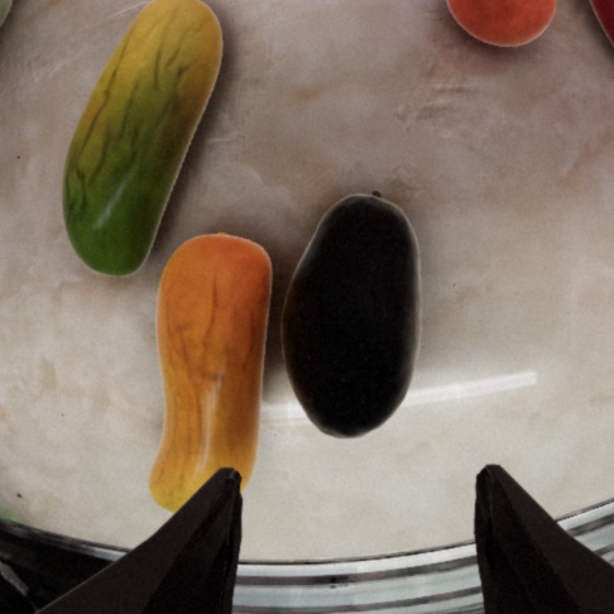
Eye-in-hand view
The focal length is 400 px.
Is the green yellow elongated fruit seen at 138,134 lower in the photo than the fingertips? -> no
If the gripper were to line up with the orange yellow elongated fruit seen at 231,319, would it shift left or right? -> left
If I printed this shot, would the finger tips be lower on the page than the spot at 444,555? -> no
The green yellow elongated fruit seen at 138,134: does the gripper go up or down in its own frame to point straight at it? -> up
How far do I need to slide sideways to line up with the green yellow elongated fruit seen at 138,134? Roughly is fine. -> 8 centimetres to the left
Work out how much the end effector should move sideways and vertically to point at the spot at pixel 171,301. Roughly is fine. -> 6 centimetres to the left, 3 centimetres up
